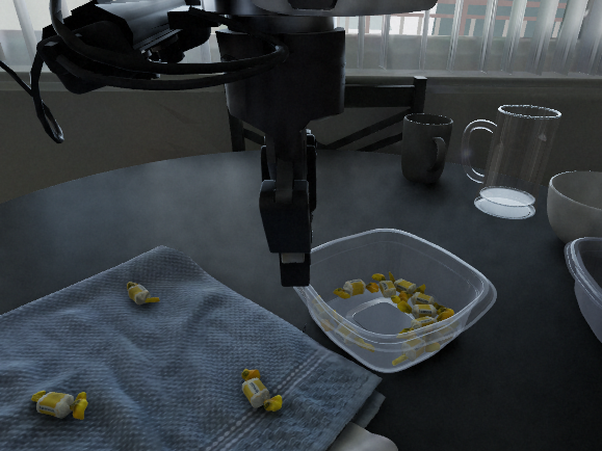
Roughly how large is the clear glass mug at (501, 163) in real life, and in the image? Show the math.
Physical size ≈ 17.4 cm
Endpoints: (488, 213), (517, 105)
Apparent size = √((517 − 488)² + (213 − 105)²) = 112 px
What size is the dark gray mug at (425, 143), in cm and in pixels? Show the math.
Physical size ≈ 13.2 cm
Endpoints: (422, 182), (429, 114)
Apparent size = √((429 − 422)² + (182 − 114)²) = 68 px
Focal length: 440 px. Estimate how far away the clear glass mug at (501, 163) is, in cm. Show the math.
Distance = focal length × physical size / apparent size = 440 × 17.4 / 112 = 68.4 cm
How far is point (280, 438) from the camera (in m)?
0.316
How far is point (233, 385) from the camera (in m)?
0.359
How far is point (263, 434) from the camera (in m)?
0.318
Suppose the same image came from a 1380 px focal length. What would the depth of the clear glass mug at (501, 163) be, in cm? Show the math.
Distance = focal length × physical size / apparent size = 1380 × 17.4 / 112 = 214.4 cm
